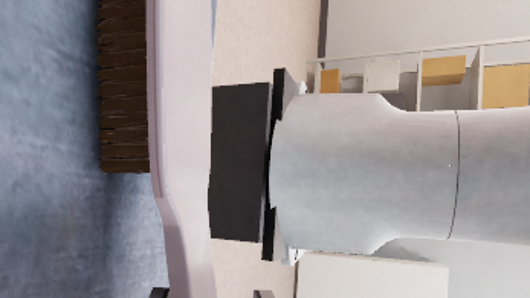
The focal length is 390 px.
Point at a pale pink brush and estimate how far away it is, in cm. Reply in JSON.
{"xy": [148, 72], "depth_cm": 13.0}
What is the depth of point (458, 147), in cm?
29.5
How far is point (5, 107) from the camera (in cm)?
11.3
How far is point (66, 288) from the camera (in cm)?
13.7
